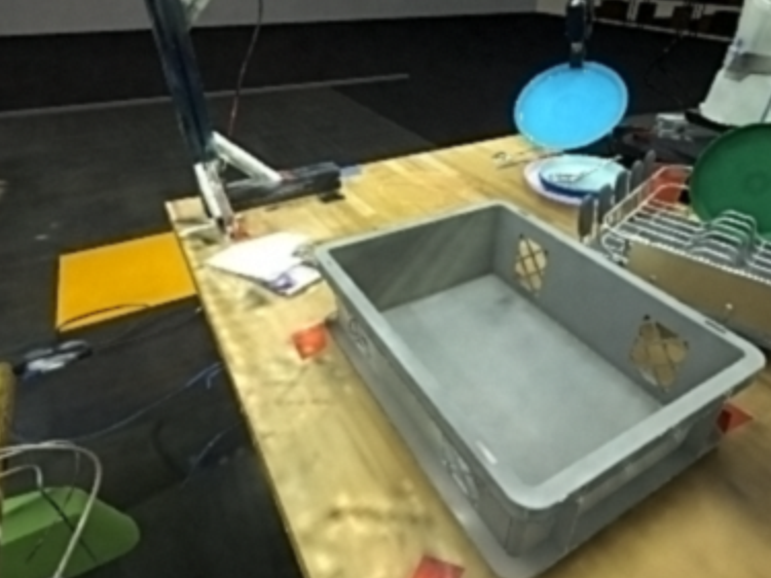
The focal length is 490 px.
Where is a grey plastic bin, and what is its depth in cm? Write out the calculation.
Position in the image: (545, 408)
Edge pixels: (452, 209), (648, 493)
Span in pixels = sqrt((648 - 452)**2 + (493 - 209)**2) = 345 px
True span ~ 40.9 cm
Depth = focal length * true span / span in pixels = 490 * 40.9 / 345 = 58.1 cm
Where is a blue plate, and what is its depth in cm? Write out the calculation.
Position in the image: (580, 99)
Edge pixels: (516, 105), (627, 105)
Span in pixels = 627 - 516 = 111 px
True span ~ 17.7 cm
Depth = focal length * true span / span in pixels = 490 * 17.7 / 111 = 78.1 cm
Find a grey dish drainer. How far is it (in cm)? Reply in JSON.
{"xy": [737, 282], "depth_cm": 56.0}
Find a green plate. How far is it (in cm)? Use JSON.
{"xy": [739, 175], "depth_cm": 77.3}
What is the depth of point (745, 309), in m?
0.57
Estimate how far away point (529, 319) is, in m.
0.67
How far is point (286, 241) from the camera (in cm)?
80.9
